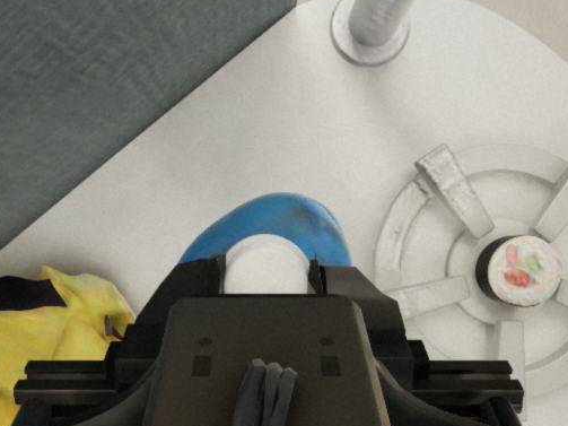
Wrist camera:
1. So how far away from us is the sushi roll toy seen at [531, 260] in this picture? Roughly is fine.
0.30 metres
2. Depth reading at the surface at [123, 286]? Roughly is fine.
0.33 metres
3. is the camera less than 0.03 metres away from the surface at [328, 406]
Reply YES or NO.
NO
4. farther from camera: the surface at [204, 347] than the surface at [556, 379]? Reply YES or NO.
NO
5. In this picture, how far from the camera is the surface at [46, 418]? Roughly is fine.
0.12 metres
